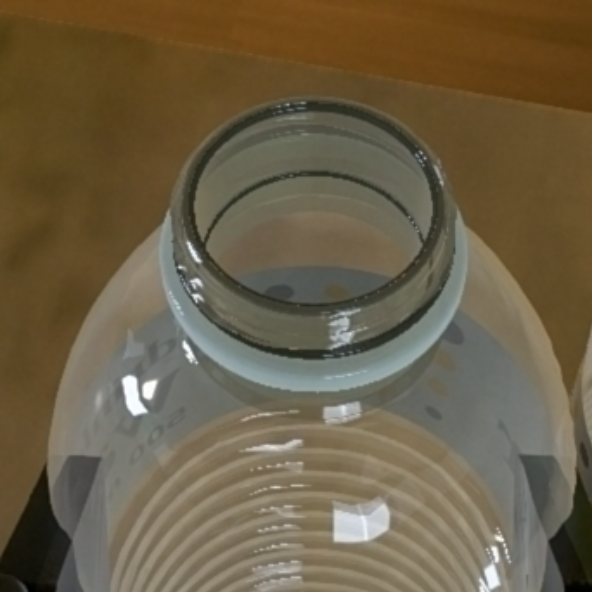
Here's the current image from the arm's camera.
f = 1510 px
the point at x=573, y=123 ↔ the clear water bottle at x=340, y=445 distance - 11.8 inches.
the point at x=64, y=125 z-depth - 16.7 inches.
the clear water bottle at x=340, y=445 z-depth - 5.6 inches.
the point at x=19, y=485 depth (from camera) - 14.8 inches.
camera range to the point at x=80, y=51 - 17.2 inches.
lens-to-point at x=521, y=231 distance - 16.1 inches.
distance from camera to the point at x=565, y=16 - 61.1 inches.
